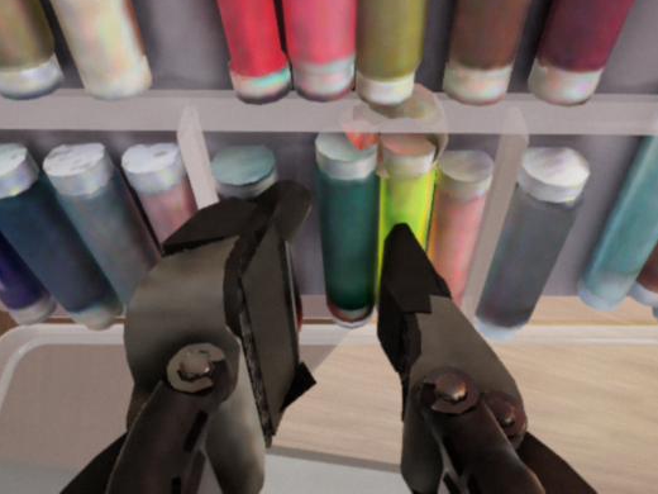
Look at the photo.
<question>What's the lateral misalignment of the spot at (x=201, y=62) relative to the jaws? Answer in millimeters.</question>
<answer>Probably 30 mm to the left.</answer>
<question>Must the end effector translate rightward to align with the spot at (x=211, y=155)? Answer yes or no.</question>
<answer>No</answer>
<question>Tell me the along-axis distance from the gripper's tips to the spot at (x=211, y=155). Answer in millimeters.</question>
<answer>9 mm or so.</answer>
